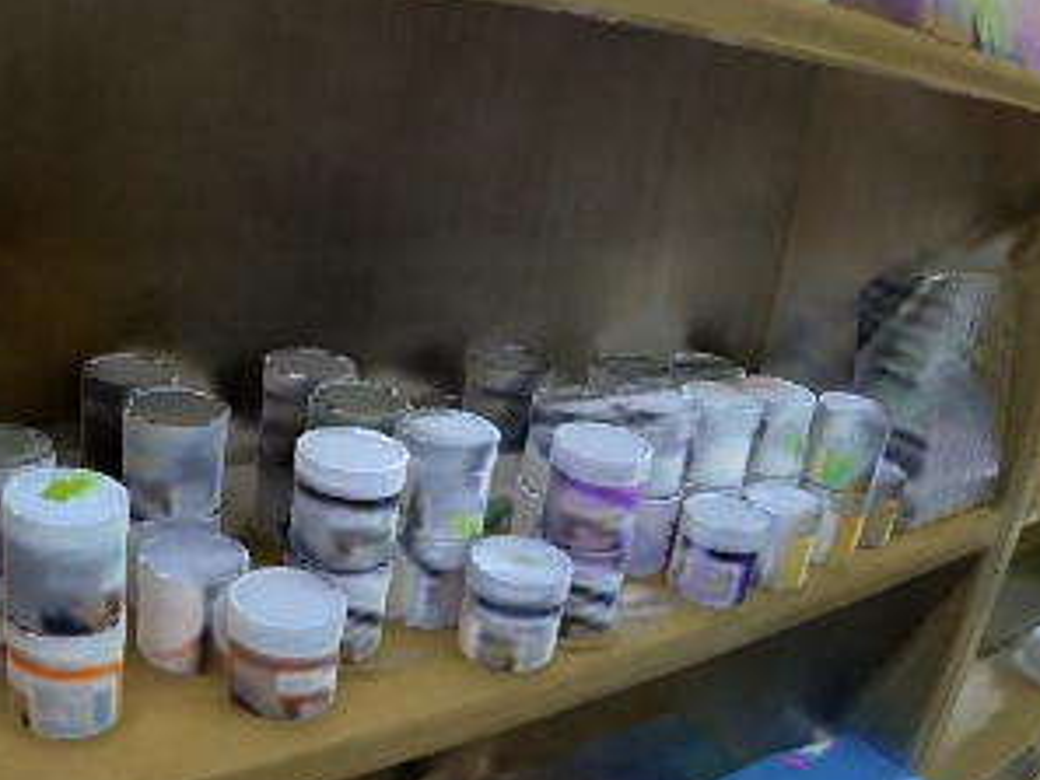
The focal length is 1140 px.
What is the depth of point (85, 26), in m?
0.597
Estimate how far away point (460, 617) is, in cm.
58.1
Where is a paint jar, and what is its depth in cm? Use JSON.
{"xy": [583, 501], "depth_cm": 57.2}
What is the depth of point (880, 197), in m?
0.927
